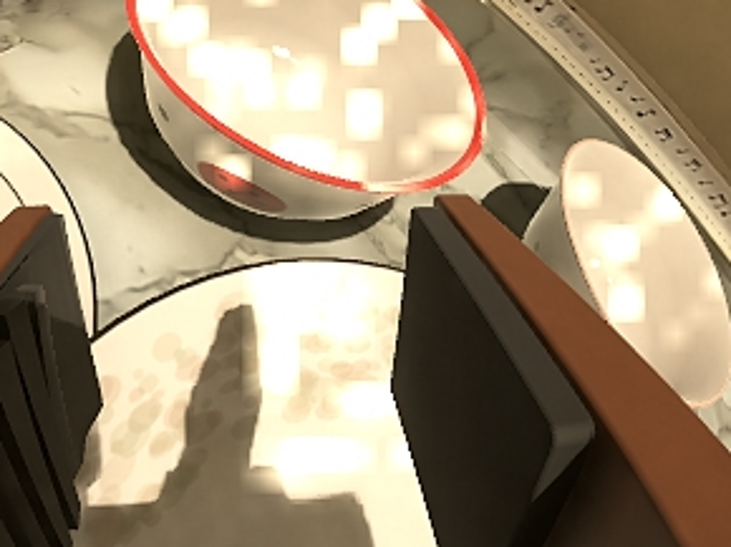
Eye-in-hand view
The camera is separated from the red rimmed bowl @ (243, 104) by 7.9 inches.
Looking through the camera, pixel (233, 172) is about 5.7 inches away.
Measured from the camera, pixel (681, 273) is 9.4 inches away.
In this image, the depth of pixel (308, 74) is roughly 8.6 inches.
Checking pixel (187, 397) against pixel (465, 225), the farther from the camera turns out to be pixel (187, 397).
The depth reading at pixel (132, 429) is 4.7 inches.
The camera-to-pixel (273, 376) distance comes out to 5.9 inches.
